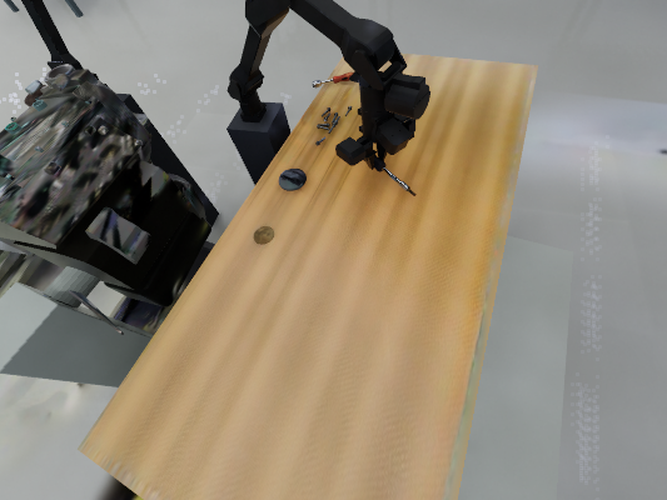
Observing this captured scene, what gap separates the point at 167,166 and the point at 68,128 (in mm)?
663

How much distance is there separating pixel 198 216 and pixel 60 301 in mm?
463

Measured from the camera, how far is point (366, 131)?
0.624m

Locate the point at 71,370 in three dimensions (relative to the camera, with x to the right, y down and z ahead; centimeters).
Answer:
(-74.2, 34.1, 82.0)

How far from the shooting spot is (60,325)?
75.8 cm

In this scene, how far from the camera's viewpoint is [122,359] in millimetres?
966

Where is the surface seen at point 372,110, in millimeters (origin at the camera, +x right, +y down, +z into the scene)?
(74, -272, 575)

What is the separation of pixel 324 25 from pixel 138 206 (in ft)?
2.140

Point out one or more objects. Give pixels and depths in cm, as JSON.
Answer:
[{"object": "engine block", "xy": [75, 199], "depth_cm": 66.9}]

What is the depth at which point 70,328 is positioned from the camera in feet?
2.570

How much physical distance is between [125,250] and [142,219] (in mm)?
103

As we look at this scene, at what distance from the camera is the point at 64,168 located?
2.163 ft

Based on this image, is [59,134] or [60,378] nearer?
[59,134]

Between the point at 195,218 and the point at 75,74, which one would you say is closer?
the point at 75,74

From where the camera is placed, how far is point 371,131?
24.23 inches

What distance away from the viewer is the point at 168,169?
1313 millimetres

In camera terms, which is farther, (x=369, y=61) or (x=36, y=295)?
(x=36, y=295)

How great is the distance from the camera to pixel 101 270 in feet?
2.427
